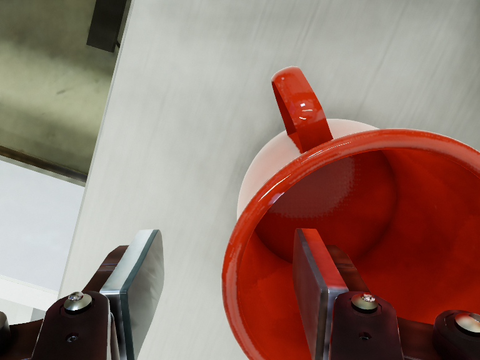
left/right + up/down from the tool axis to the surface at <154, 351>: 0.045 meters to the left, 0.093 meters down
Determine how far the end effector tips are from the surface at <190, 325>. 0.100 meters
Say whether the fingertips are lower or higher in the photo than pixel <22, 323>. Higher
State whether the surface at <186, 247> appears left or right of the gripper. Left
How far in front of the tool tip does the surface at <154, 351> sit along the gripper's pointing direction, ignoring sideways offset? 0.060 meters
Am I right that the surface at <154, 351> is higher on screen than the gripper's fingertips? No
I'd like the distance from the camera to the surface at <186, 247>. 0.189 meters
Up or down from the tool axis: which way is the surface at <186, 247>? Down
